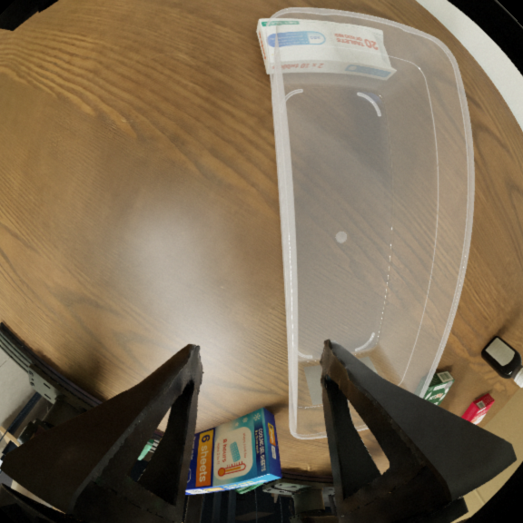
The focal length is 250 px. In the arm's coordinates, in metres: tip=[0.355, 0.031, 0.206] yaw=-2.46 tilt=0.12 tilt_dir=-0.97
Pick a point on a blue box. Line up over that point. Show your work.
Blue box: pixel (253, 448)
Going straight down, the gripper lands at: (256, 255)
Offset right in the image: about -0.010 m
Offset up in the image: about -0.230 m
Image right, in the arm's axes = (cos(yaw), sin(yaw)) = (cos(-2.46), sin(-2.46)) = (-0.777, -0.630)
Image up, in the arm's axes = (-sin(yaw), cos(yaw)) = (0.630, -0.777)
Move = offset right * image right + offset up * image up = -0.010 * (-0.777, -0.630) + (-0.230) * (0.630, -0.777) = (-0.137, 0.185) m
Goal = tip + move = (0.355, 0.031) + (-0.137, 0.185) = (0.218, 0.216) m
Distance to move = sqrt((-0.137)^2 + 0.185^2) = 0.230 m
Lined up to begin with (within 0.02 m)? 0.230 >= 0.02, so no
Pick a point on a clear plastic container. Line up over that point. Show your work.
Clear plastic container: pixel (409, 188)
Going straight down, the gripper lands at: (256, 255)
Offset right in the image: about 0.136 m
Offset up in the image: about 0.068 m
Image right, in the arm's axes = (cos(yaw), sin(yaw)) = (cos(-2.46), sin(-2.46)) = (-0.777, -0.630)
Image up, in the arm's axes = (-sin(yaw), cos(yaw)) = (0.630, -0.777)
Move = offset right * image right + offset up * image up = 0.136 * (-0.777, -0.630) + 0.068 * (0.630, -0.777) = (-0.063, -0.139) m
Goal = tip + move = (0.355, 0.031) + (-0.063, -0.139) = (0.292, -0.108) m
Distance to move = sqrt((-0.063)^2 + (-0.139)^2) = 0.153 m
Lined up to begin with (within 0.02 m)? 0.153 >= 0.02, so no
